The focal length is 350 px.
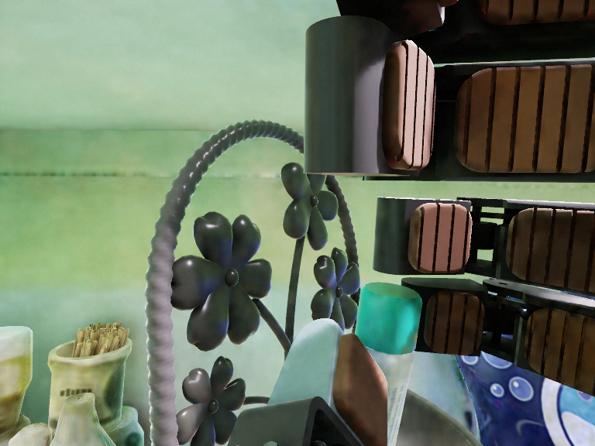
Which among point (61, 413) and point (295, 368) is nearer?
point (295, 368)

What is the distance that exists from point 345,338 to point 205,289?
0.148 ft

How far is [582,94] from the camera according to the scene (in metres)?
0.058

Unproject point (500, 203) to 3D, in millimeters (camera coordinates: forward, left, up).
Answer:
(93, -53, 5)

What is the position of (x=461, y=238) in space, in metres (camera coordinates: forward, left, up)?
(0.089, -0.041, -0.004)

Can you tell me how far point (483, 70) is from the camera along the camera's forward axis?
6.0cm

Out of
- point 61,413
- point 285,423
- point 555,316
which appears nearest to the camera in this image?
point 285,423

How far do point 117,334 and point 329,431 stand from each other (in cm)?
22.6

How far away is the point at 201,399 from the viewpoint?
10.2 centimetres

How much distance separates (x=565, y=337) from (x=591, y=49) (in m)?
0.066

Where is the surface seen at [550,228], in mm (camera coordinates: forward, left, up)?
(82, -59, -1)

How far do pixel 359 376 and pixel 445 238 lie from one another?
0.040m

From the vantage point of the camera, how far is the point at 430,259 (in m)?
0.088

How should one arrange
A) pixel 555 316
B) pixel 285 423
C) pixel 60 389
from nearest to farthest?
pixel 285 423 → pixel 555 316 → pixel 60 389

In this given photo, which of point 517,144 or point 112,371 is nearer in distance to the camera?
point 517,144

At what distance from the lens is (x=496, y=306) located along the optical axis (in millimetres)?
106

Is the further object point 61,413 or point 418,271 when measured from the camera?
point 61,413

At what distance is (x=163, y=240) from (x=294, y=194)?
0.066m

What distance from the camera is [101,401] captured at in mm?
231

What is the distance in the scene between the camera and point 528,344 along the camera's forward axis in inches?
3.73

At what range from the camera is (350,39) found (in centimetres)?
4.4

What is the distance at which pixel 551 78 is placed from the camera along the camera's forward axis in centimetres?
5.9
